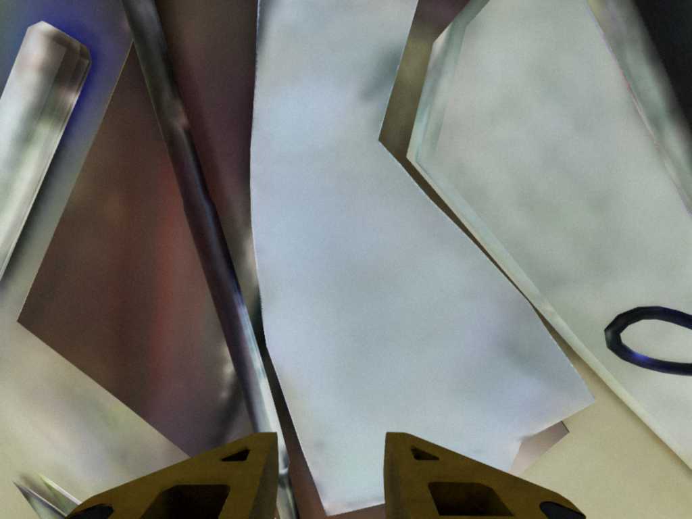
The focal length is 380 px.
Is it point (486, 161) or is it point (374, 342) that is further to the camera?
point (374, 342)

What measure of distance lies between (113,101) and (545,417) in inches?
6.26

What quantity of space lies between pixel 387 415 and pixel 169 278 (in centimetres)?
8.2

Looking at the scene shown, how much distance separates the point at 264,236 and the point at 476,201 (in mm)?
56

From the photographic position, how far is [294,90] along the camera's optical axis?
92 mm

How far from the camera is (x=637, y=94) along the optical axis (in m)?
0.090

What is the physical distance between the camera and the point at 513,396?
0.117 m

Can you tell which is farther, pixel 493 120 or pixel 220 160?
pixel 220 160

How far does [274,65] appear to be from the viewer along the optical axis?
9.2cm

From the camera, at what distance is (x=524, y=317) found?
0.350 feet

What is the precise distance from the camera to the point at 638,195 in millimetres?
97

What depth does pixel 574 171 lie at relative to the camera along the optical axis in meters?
0.094

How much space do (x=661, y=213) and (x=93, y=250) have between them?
16.0cm

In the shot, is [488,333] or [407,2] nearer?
[407,2]

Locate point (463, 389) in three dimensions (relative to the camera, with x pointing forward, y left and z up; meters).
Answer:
(0.118, -0.036, -0.040)

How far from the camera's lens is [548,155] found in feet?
0.305

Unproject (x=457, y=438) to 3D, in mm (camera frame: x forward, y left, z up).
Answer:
(125, -37, -58)
